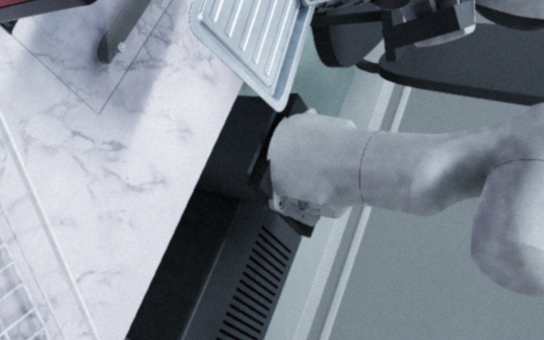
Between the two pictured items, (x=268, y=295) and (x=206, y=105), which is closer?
(x=206, y=105)

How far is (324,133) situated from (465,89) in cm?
75.2

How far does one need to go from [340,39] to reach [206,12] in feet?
3.978

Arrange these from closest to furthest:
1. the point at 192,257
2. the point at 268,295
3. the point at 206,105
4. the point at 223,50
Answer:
the point at 223,50, the point at 206,105, the point at 192,257, the point at 268,295

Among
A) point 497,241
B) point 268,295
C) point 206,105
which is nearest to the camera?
point 497,241

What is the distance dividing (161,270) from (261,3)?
62.2 centimetres

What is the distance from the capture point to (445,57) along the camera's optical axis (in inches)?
59.16

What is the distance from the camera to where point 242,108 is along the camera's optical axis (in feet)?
2.704

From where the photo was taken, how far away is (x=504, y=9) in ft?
1.863

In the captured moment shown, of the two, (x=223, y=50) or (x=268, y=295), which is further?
(x=268, y=295)

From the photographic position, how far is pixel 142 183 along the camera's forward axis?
1.870 feet

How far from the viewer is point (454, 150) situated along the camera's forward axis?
2.165 ft

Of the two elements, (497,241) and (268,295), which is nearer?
(497,241)

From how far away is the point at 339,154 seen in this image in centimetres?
71.6

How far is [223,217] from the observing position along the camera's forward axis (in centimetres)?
89.8

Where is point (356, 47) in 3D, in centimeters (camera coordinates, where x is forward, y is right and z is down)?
(160.3, 25.7, -39.2)

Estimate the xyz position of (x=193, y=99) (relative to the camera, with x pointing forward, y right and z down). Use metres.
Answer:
(0.625, -0.105, -0.092)

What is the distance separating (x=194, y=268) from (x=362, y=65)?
1.080m

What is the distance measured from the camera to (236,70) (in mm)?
380

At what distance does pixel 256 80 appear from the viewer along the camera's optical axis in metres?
0.422

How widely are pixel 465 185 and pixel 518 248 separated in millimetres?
147

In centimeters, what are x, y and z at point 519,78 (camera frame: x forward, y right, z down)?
(136.3, 60.6, -23.5)

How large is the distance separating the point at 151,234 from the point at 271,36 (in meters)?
0.300
